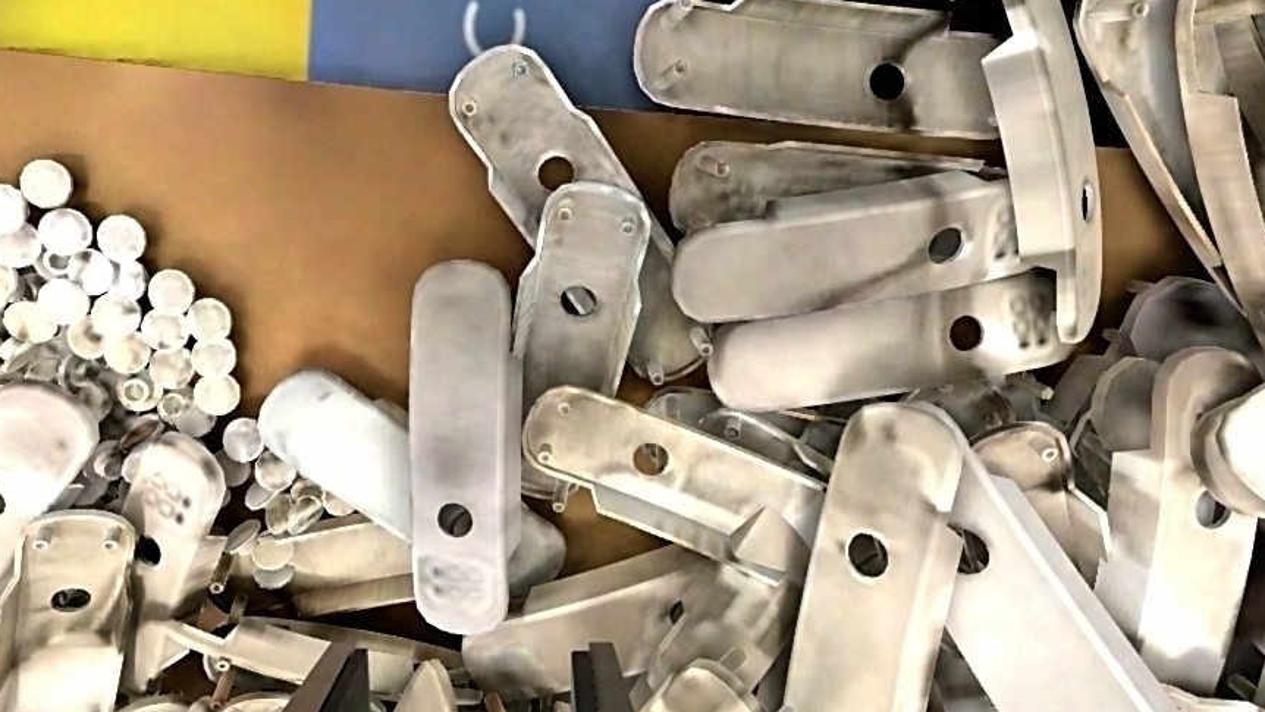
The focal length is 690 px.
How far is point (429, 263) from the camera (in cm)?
17.5
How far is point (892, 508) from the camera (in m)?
0.14
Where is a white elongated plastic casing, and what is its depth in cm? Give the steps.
Location: (463, 392)
Endpoints: (465, 260), (465, 633)
Apparent size = 633 - 260 = 373 px
Actual size: about 9.3 cm
Distance = focal length * actual size / apparent size = 690 * 9.3 / 373 = 17.2 cm
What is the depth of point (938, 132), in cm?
16.2
